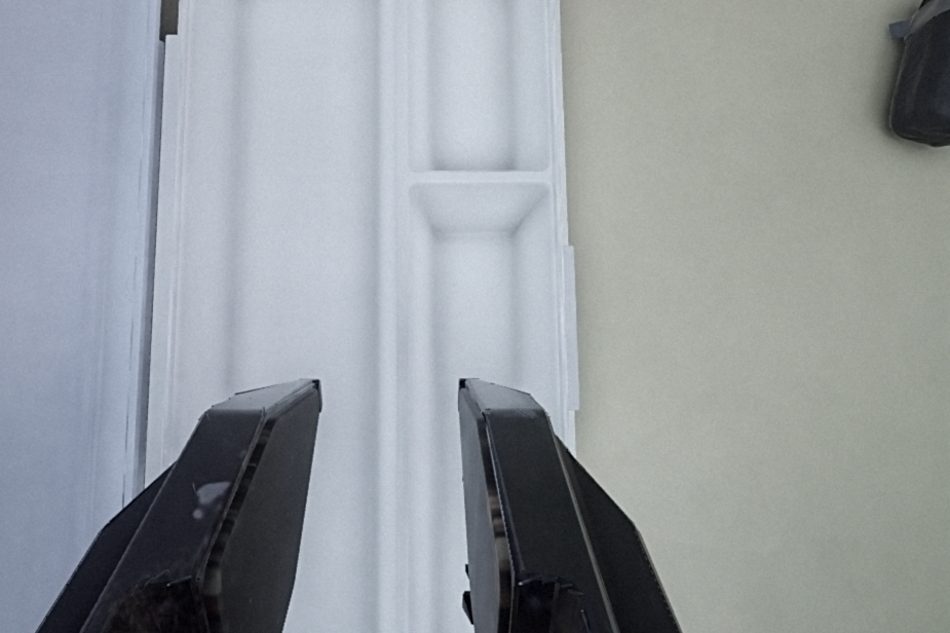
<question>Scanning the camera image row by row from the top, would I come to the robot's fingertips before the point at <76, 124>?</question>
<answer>no</answer>
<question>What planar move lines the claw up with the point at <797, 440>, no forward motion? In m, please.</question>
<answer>right 0.094 m, down 0.034 m</answer>
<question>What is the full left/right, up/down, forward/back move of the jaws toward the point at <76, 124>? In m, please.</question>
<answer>left 0.068 m, up 0.036 m, forward 0.050 m</answer>
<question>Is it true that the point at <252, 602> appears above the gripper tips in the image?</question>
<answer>no</answer>
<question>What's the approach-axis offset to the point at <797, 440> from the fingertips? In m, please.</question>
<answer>about 0.034 m</answer>
